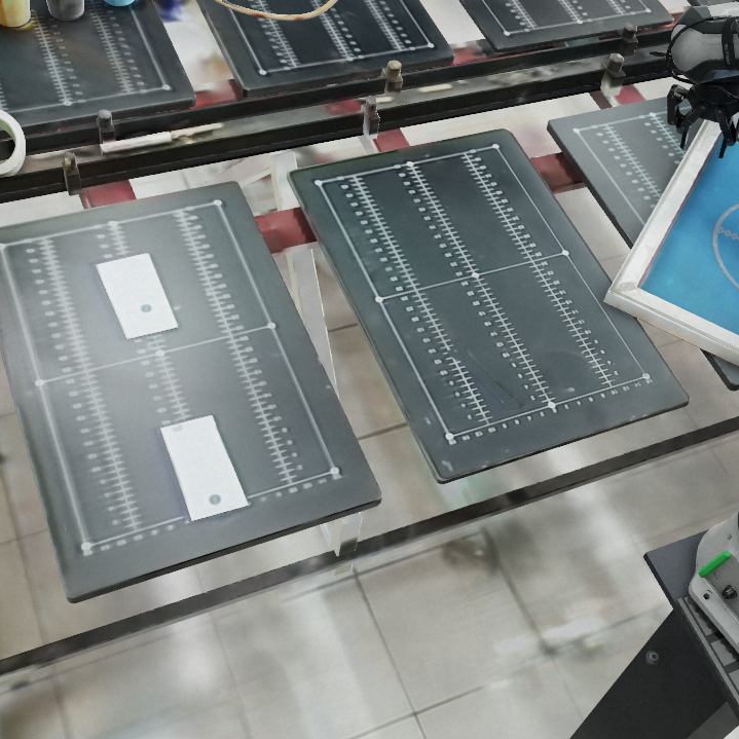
Input: Does the camera see the white rectangular card near (x=218, y=493) at a greater distance than the point at (x=639, y=152)?
1. No
2. Yes
Output: 1
Input: Give the depth of the point at (x=699, y=305) relative to the camera.
1. 0.92m
2. 1.64m
3. 2.92m
Output: 2
Input: In three-dimensional space, how far apart are the white rectangular card near (x=218, y=493) and the point at (x=699, y=305)?
1. 0.49m
2. 0.79m
Output: 2
Input: Estimate the real-world distance between the point at (x=562, y=371) and the point at (x=442, y=658).
1. 0.83m
2. 1.67m
3. 1.18m
Output: 1
Input: What is the distance between the camera and the point at (x=562, y=371)?
1. 1.54m
2. 0.86m
Output: 1
Input: Give me the range from the camera to the point at (x=442, y=658).
1. 2.13m
2. 3.04m
Output: 1
